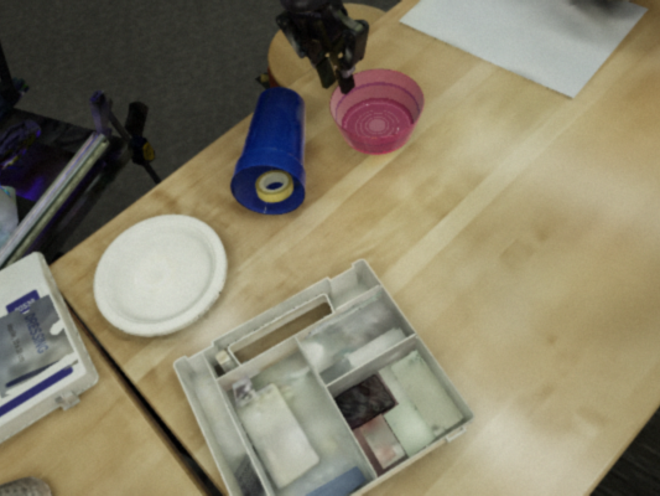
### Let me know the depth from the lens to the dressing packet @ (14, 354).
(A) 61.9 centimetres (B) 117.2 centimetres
(A) 61.9 centimetres

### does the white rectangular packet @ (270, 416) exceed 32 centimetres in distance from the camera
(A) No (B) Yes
(B) Yes

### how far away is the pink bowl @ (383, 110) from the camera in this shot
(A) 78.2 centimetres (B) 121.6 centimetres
(A) 78.2 centimetres

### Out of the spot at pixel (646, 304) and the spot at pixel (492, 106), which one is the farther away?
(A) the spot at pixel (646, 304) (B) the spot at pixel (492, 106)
(B) the spot at pixel (492, 106)

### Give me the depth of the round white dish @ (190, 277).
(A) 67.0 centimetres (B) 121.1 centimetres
(A) 67.0 centimetres

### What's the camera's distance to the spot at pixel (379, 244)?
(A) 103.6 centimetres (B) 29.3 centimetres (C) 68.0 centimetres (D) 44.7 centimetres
(C) 68.0 centimetres

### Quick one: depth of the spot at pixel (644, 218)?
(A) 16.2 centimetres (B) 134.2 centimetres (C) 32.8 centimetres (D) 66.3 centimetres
(D) 66.3 centimetres

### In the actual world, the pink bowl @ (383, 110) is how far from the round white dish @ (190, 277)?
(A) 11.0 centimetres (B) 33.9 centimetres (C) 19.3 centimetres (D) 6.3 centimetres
(B) 33.9 centimetres

